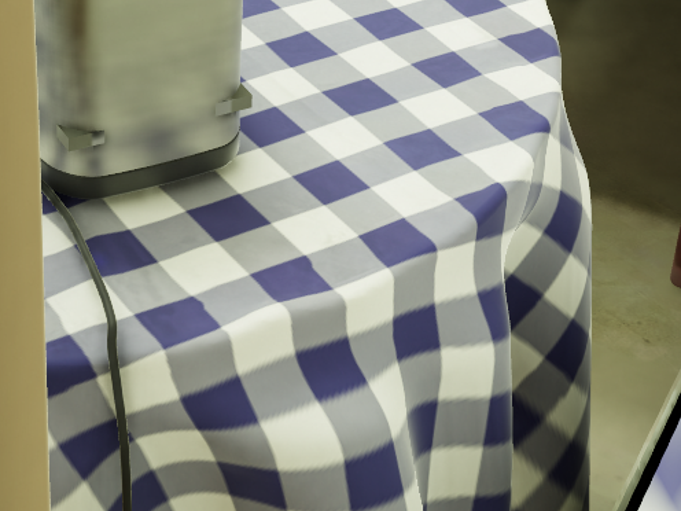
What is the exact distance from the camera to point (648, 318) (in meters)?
2.371

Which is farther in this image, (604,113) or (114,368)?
(604,113)

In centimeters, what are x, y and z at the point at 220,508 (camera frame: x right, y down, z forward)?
(-8.1, 17.2, 119.5)

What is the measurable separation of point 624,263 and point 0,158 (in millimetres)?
2087

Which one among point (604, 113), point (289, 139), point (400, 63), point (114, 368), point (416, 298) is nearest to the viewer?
point (114, 368)

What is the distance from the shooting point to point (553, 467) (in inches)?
59.54

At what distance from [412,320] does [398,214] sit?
0.080 m

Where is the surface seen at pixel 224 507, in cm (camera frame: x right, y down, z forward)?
(-7.8, 17.0, 119.3)

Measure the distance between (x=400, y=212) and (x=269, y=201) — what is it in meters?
0.092

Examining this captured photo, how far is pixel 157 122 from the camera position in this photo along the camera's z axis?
1199mm

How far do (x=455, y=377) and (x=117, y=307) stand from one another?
0.250m

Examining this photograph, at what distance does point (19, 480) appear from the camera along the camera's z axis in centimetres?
49.9

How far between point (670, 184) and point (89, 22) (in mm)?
1634

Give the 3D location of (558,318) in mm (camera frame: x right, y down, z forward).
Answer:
(178, 51, 1436)

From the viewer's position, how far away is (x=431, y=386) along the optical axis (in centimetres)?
122.4

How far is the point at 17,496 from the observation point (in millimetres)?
501

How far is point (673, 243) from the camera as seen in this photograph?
8.239 feet

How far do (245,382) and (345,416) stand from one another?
6.9 centimetres

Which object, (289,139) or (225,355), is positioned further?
(289,139)

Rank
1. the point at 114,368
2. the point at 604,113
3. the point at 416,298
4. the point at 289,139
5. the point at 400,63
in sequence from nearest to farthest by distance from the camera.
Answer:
the point at 114,368
the point at 416,298
the point at 289,139
the point at 400,63
the point at 604,113

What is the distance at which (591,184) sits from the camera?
2.612m

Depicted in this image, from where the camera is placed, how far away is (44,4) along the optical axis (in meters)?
1.140

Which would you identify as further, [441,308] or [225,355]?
[441,308]
